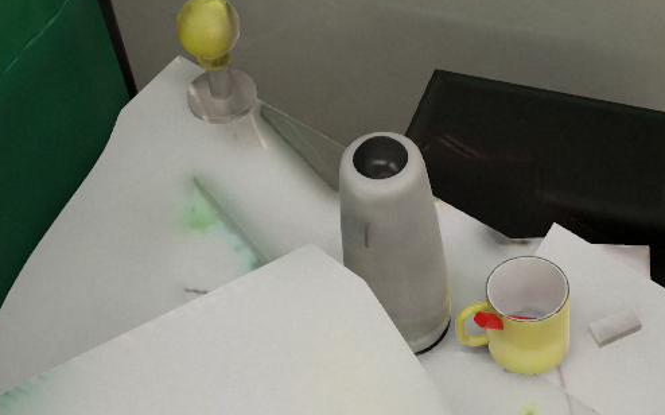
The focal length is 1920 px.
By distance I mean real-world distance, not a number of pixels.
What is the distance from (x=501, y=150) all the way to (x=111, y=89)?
1.621 ft

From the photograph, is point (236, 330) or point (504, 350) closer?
point (236, 330)

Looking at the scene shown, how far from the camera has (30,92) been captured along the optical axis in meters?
1.994

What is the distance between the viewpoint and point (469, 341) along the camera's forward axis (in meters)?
1.923

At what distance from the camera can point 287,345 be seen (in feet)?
5.465

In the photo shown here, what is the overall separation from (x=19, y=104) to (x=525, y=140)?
0.672 meters

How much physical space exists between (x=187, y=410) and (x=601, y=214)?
79.4 centimetres

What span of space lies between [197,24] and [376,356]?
0.573 metres

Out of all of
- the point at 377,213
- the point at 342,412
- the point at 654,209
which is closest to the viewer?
the point at 342,412

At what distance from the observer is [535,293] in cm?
194.4

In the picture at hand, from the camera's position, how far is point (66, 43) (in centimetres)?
202.7

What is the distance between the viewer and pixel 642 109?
7.771 ft

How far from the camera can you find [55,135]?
2.064 m

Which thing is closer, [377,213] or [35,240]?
[377,213]

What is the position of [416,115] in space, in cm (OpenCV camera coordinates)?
(10.5, -11.5, 239.9)

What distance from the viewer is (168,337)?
168.3cm

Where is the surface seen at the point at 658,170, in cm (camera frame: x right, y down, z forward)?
(39.2, -4.4, 230.5)
